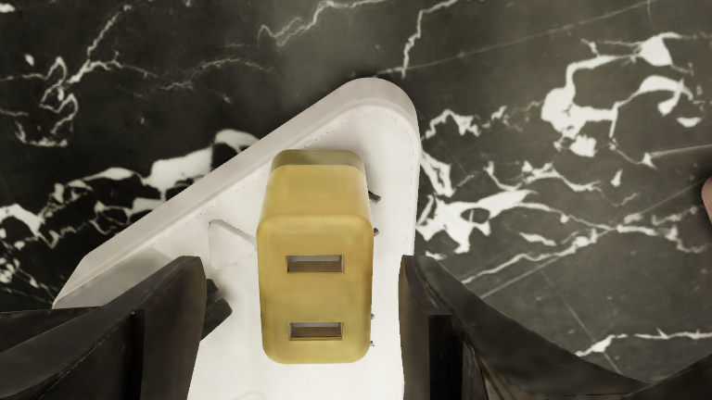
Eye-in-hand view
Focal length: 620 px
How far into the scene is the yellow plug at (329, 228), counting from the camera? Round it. It's 14 cm away.
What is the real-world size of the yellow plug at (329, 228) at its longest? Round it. Looks like 6 cm.
